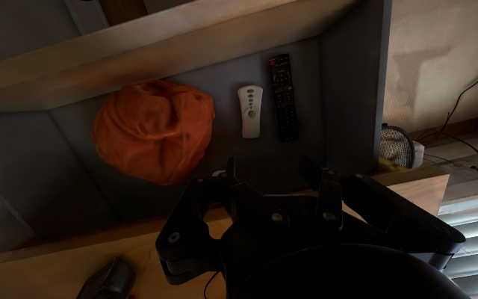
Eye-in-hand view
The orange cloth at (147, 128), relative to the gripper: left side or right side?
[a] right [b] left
b
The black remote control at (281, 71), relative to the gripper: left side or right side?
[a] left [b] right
b
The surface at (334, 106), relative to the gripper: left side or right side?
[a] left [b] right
b
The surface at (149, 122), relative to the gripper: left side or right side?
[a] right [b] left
b
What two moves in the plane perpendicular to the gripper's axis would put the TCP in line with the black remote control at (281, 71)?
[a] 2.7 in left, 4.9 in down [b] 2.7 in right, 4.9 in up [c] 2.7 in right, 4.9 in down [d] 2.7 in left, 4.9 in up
b
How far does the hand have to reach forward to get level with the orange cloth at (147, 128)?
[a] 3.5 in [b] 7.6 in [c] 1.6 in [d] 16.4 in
a
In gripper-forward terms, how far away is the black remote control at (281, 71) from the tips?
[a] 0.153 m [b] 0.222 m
b
